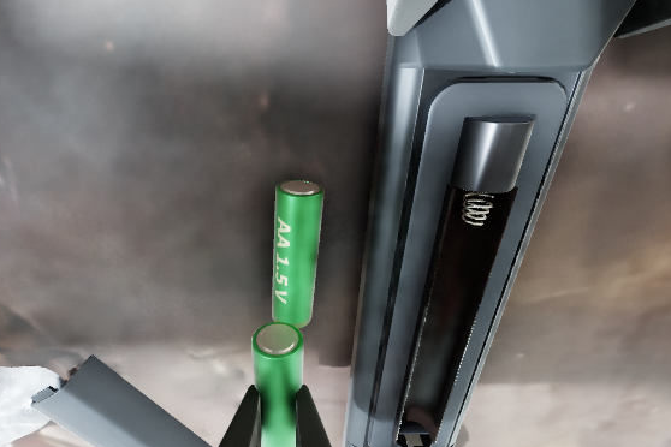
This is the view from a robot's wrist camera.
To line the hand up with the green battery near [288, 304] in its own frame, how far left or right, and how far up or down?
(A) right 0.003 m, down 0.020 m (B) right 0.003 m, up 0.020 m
B
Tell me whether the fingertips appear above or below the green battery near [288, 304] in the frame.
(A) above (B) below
B
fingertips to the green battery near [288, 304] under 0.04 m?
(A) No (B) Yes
B
